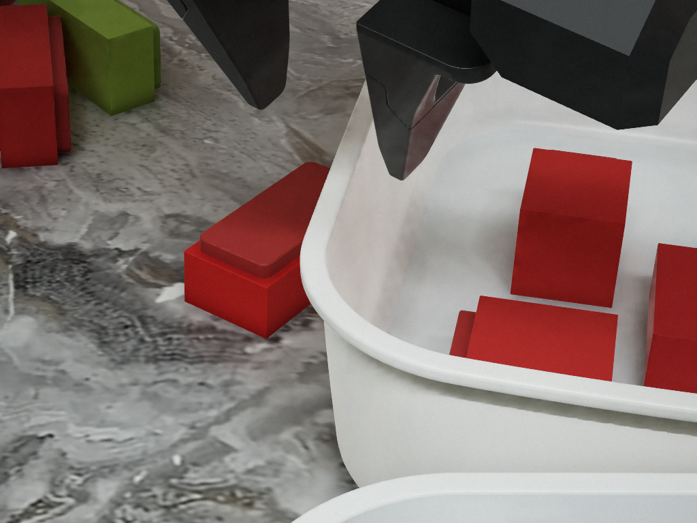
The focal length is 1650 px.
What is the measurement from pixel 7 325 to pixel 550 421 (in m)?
0.188

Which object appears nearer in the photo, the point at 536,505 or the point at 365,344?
the point at 536,505

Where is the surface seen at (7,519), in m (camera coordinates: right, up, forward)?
(-0.088, -0.067, 0.427)

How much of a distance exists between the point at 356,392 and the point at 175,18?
1.005 feet

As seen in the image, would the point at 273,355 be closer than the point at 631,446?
No

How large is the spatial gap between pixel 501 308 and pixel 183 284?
113mm

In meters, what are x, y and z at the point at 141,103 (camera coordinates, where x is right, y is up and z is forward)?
(-0.076, 0.058, 0.611)

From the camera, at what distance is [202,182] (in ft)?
1.865

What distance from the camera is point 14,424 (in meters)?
0.458

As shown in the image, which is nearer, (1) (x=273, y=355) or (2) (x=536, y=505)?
(2) (x=536, y=505)

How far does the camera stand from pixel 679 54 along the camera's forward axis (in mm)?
301

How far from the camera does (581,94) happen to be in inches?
12.16

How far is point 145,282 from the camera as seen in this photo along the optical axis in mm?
518

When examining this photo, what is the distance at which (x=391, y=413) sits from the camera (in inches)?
15.71

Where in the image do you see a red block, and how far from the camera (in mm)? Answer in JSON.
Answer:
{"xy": [587, 227], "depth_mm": 498}

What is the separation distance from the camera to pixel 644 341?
498 mm

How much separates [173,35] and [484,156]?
149mm

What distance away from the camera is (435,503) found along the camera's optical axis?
344 mm
